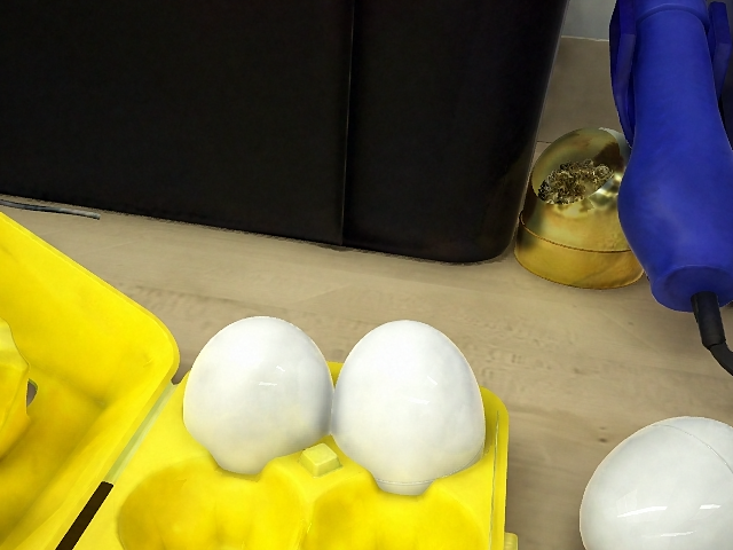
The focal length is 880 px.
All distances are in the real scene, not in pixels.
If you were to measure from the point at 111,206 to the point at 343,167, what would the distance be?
13.3cm

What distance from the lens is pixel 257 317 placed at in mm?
249

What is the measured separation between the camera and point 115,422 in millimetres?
270

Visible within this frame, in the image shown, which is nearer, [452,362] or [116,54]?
[452,362]

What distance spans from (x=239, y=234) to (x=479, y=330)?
14.6 centimetres

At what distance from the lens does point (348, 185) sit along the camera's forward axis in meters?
0.433

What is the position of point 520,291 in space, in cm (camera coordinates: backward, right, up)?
(-42.1, 7.4, -0.8)

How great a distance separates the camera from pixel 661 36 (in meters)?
0.390

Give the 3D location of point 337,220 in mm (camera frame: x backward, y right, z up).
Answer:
(-440, -15, 27)

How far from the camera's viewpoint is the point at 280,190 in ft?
1.453

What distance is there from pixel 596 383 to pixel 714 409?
4.5 centimetres

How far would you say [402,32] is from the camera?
395 mm

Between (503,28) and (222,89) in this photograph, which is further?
(222,89)

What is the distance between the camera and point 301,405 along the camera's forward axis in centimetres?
24.1

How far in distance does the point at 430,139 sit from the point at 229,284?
11.6 centimetres

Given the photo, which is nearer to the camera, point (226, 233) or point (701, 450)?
point (701, 450)

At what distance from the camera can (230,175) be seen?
0.446m
